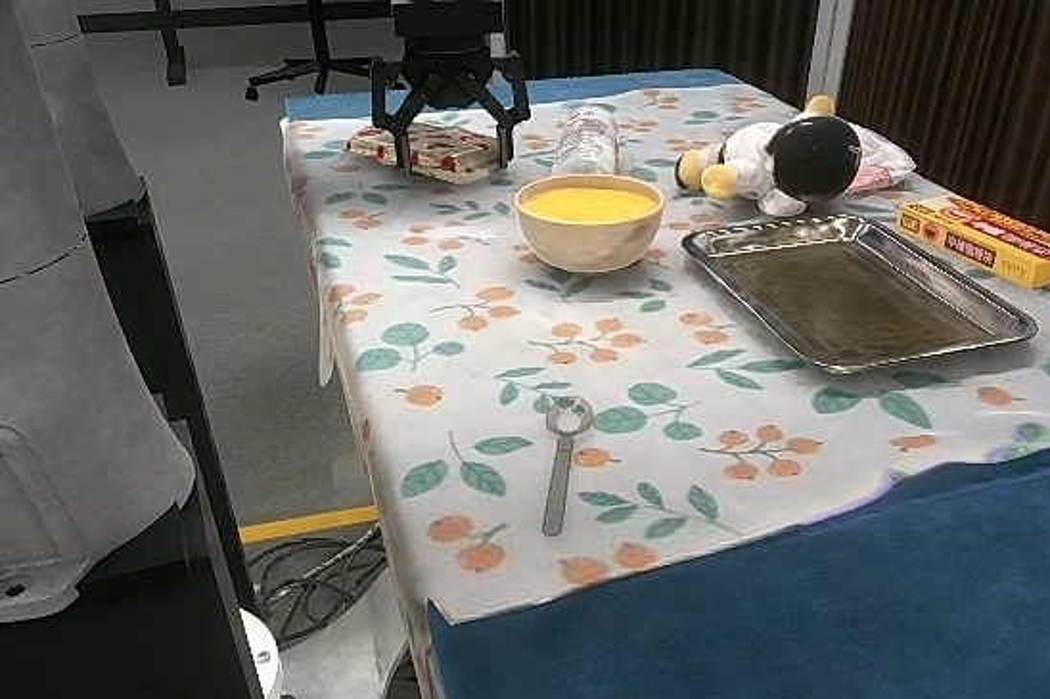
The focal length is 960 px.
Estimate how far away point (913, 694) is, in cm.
40.9
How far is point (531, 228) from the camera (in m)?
0.724
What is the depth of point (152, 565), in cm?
45.5
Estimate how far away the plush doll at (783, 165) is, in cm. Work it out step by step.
Actual size ≈ 13.7 cm
Edges: (710, 197), (856, 134)
Size in pixels = √((856 - 710)² + (197 - 134)²) = 159 px
Depth = focal length · actual size / size in pixels = 960 · 13.7 / 159 = 82.7 cm
